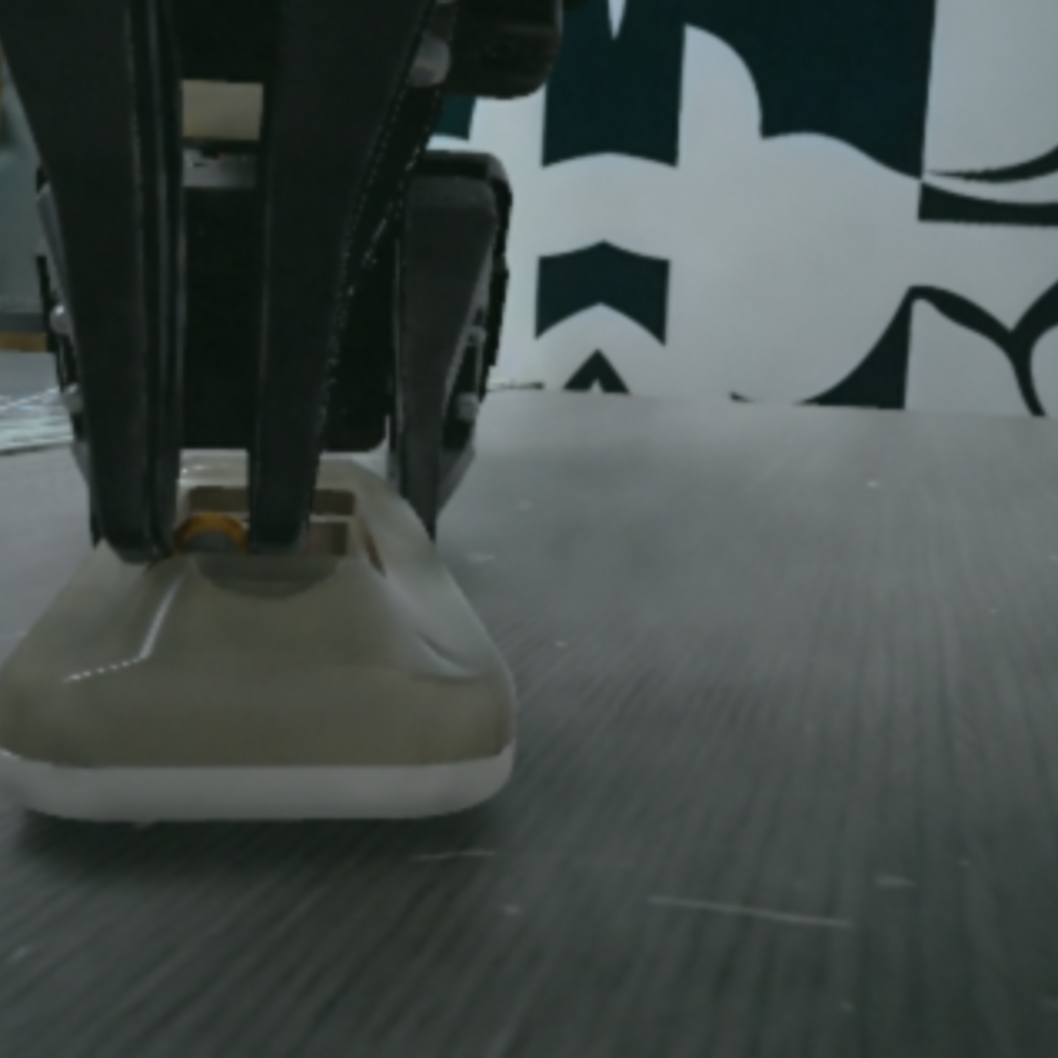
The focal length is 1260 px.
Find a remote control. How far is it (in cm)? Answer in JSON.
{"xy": [277, 677], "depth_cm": 11.2}
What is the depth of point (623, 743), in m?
0.148
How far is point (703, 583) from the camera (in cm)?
24.0
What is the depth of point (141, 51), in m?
0.118
